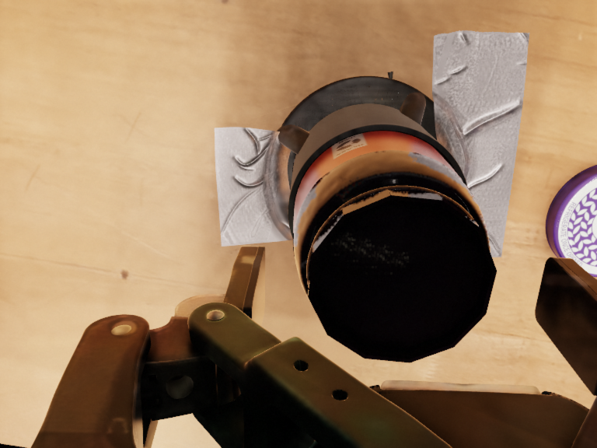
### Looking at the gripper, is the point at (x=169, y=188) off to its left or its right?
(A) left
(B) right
(A) left

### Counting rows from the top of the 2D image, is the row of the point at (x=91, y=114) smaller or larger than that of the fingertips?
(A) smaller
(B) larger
(A) smaller

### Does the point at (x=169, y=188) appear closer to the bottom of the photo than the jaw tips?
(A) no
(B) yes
(A) no

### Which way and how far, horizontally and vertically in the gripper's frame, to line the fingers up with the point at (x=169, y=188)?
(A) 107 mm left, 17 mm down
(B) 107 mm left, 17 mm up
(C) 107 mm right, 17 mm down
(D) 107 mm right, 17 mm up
(A) 107 mm left, 17 mm down

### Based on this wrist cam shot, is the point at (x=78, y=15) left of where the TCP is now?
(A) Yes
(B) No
(A) Yes

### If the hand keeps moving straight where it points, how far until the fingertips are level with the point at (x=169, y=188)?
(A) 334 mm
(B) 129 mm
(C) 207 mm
(B) 129 mm

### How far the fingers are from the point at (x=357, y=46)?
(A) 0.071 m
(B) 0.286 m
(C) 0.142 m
(C) 0.142 m

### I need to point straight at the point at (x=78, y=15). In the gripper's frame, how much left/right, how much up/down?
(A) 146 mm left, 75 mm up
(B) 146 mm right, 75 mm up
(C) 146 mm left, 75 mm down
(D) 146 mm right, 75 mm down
(A) 146 mm left, 75 mm up

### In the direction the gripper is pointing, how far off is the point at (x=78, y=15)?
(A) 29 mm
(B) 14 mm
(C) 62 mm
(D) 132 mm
(D) 132 mm

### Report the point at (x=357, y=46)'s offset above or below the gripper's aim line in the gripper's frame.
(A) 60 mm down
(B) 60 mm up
(B) 60 mm up

